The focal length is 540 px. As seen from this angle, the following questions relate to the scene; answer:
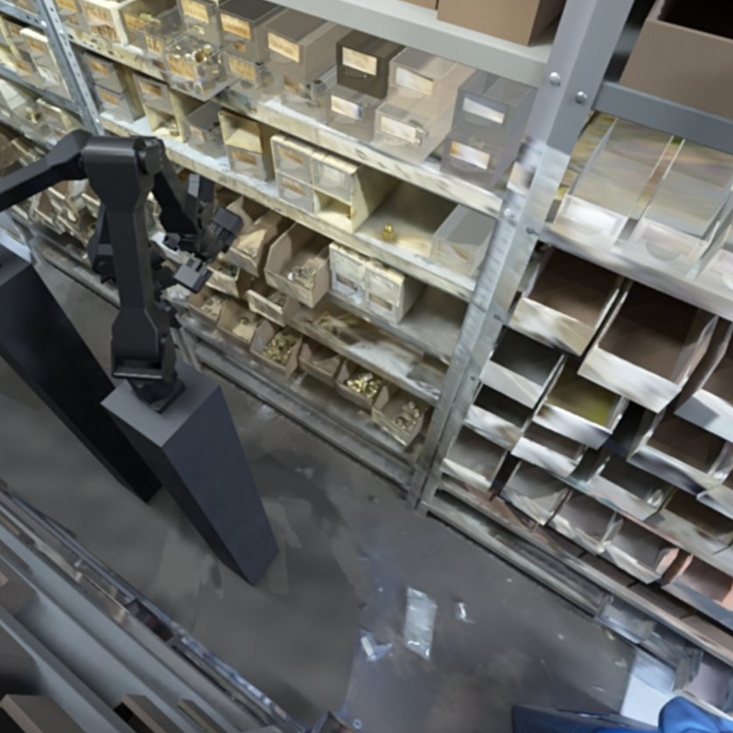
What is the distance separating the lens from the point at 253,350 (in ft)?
5.04

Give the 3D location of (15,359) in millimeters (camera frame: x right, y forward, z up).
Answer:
(-756, 1118, 15)

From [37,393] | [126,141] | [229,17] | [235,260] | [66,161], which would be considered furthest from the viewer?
[37,393]

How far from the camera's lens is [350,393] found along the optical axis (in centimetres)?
149.4

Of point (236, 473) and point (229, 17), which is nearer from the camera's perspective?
point (229, 17)

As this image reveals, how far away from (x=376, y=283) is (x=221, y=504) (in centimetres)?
59.3

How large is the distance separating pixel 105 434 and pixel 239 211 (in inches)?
29.92

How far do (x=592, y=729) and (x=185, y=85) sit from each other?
155.3cm

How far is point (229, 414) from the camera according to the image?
3.263 ft

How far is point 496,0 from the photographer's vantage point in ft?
2.03

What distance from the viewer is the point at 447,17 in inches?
26.03

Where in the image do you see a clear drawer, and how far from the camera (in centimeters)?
[78, 20], 102.1 centimeters

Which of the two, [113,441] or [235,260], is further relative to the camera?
[113,441]

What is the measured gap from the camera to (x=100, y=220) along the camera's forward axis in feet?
3.49

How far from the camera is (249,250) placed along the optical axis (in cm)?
126.9

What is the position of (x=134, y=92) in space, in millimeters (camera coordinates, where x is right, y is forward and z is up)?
(-527, 1179, 622)

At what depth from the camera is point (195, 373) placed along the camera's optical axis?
917 mm

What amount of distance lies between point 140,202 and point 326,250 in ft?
2.08
